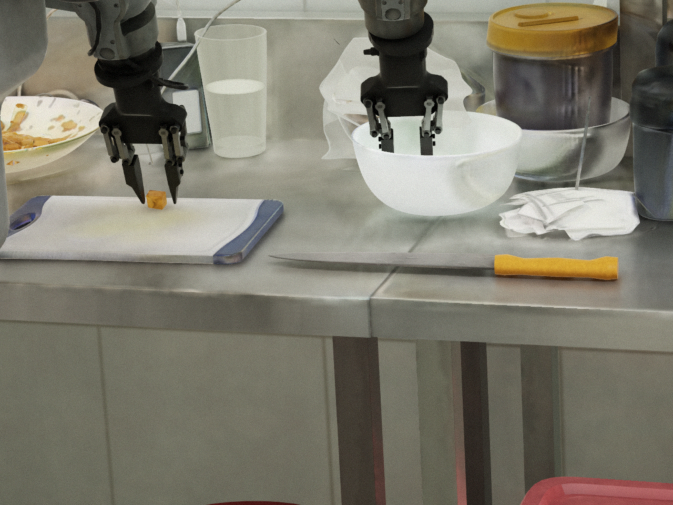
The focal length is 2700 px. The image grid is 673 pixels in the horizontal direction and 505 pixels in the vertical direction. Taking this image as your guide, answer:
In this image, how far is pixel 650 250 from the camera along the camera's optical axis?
9.083ft

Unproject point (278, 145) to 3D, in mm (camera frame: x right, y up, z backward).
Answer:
(-69, 127, -3229)

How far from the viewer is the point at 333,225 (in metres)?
2.908

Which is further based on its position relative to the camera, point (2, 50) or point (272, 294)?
point (272, 294)

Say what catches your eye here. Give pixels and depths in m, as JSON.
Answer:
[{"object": "large knife", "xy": [502, 263], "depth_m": 2.704}, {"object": "white cutting board", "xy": [195, 228], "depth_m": 2.887}, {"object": "crumpled white papers", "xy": [587, 221], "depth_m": 2.829}, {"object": "orange-yellow lid", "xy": [526, 30], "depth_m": 2.965}]

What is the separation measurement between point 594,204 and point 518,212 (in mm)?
83

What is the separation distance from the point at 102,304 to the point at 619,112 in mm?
690

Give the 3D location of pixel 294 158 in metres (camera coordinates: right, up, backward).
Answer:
(-0.050, 0.111, -3.174)

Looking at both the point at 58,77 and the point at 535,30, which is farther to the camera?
the point at 58,77

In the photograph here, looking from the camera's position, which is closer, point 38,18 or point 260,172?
point 38,18

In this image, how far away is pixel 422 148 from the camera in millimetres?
2907

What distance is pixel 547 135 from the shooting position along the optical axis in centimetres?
297.5

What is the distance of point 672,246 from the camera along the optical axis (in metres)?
2.776

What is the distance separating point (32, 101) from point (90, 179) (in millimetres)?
233

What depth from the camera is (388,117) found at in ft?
9.880

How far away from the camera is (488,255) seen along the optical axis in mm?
2747

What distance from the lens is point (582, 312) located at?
8.554 feet

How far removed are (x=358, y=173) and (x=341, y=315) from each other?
448mm
